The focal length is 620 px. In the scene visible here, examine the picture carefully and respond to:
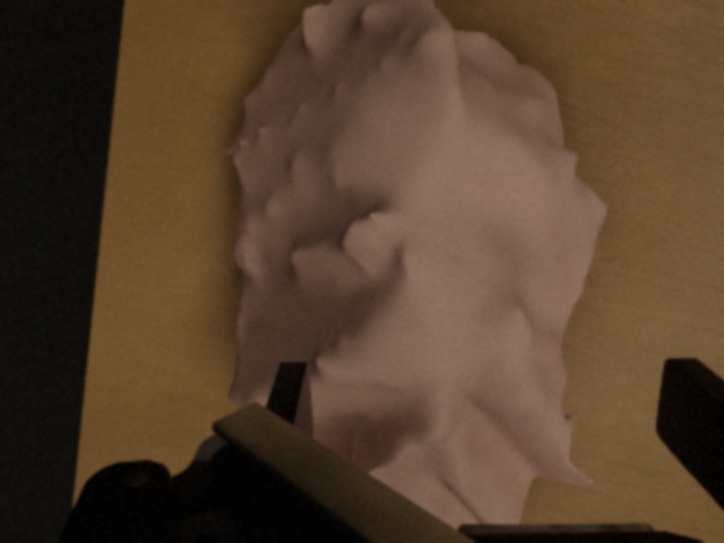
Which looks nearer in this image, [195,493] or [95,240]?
[195,493]

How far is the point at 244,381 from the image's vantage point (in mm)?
306

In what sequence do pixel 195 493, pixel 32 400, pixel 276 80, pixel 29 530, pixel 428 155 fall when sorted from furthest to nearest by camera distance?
pixel 29 530
pixel 32 400
pixel 276 80
pixel 428 155
pixel 195 493

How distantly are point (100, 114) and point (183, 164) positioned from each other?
1.10 m

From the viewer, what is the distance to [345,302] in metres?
0.26

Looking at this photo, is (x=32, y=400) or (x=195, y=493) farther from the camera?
(x=32, y=400)

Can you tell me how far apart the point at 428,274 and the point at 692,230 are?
186mm

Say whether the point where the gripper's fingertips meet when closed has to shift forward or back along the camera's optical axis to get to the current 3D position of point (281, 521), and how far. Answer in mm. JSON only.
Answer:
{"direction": "back", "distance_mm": 78}

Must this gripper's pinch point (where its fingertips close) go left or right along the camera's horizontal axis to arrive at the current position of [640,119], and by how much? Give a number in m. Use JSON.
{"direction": "right", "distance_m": 0.111}

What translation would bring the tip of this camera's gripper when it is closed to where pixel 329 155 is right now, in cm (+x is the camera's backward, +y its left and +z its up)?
(-7.9, 4.4, 7.3)

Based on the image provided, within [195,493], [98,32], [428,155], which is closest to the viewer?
[195,493]

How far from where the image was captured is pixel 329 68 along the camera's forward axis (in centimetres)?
26.3

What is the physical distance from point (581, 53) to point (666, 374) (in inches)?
8.23

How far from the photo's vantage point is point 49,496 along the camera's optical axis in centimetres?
158.9

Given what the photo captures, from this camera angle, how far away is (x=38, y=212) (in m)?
1.36

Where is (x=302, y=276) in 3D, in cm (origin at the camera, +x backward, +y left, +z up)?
(-27.5, 2.6, -0.2)

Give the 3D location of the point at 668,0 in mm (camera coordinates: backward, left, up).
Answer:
(-302, -148, 131)

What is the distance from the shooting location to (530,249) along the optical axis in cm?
25.5

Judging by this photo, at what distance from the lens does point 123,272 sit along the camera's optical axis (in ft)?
1.14

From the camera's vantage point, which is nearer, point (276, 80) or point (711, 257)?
point (276, 80)

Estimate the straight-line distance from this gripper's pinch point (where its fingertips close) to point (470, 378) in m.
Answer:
0.08

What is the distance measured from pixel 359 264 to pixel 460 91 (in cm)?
7.5

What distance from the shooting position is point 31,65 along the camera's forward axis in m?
1.26

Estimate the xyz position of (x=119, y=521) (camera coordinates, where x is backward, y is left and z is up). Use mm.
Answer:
(-96, 37, -38)

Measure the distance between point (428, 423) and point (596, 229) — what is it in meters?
0.12

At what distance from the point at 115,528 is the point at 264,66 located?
0.859 ft

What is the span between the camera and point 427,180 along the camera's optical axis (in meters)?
0.23
